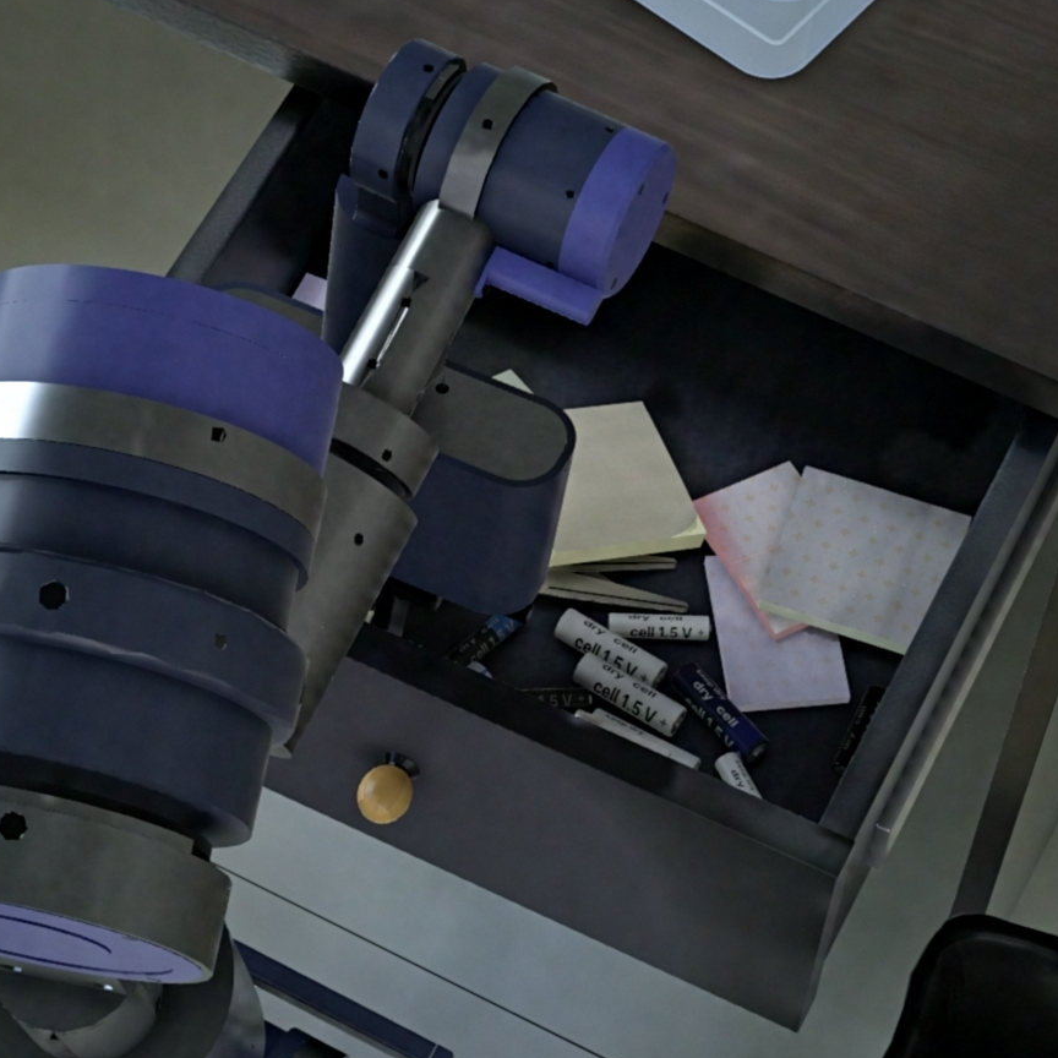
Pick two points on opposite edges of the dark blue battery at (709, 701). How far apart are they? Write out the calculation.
Actual size ≈ 5.1 cm
Endpoints: (679, 669), (760, 756)
Size in the image = √((760 - 679)² + (756 - 669)²) = 119 px
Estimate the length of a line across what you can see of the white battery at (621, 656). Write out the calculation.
Actual size ≈ 5.1 cm
Endpoints: (559, 620), (662, 680)
Size in the image = √((662 - 559)² + (680 - 620)²) = 119 px
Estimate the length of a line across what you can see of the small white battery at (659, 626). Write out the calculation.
Actual size ≈ 4.4 cm
Endpoints: (608, 625), (711, 628)
Size in the image = √((711 - 608)² + (628 - 625)²) = 103 px
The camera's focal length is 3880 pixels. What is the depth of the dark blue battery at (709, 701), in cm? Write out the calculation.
Distance = focal length · actual size / size in the image = 3880 · 5.1 / 119 = 166.3 cm
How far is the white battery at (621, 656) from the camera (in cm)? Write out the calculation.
Distance = focal length · actual size / size in the image = 3880 · 5.1 / 119 = 166.3 cm
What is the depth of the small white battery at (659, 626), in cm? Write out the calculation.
Distance = focal length · actual size / size in the image = 3880 · 4.4 / 103 = 165.7 cm
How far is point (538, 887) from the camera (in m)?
1.612
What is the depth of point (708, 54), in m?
1.646
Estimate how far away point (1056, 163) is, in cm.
162.0
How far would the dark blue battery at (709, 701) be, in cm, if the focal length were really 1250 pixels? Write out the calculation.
Distance = focal length · actual size / size in the image = 1250 · 5.1 / 119 = 53.6 cm
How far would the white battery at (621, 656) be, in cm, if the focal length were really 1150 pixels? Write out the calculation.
Distance = focal length · actual size / size in the image = 1150 · 5.1 / 119 = 49.3 cm
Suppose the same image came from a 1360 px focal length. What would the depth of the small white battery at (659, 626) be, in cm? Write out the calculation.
Distance = focal length · actual size / size in the image = 1360 · 4.4 / 103 = 58.1 cm
